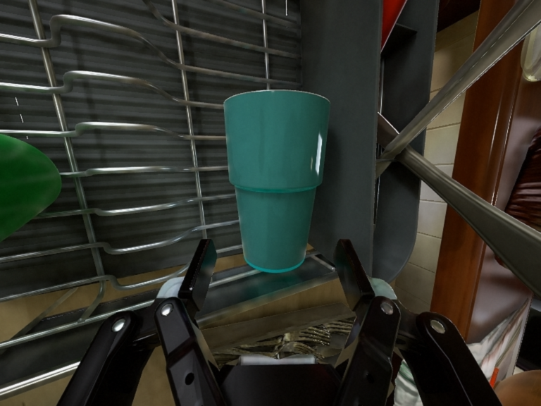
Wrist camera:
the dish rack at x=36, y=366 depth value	10.2 cm
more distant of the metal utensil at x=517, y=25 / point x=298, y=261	point x=298, y=261
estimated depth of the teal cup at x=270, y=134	11.0 cm
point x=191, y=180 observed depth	18.9 cm
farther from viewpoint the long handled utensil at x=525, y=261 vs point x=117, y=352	the long handled utensil at x=525, y=261
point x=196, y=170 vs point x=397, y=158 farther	point x=196, y=170
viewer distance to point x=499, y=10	18.8 cm
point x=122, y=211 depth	12.5 cm
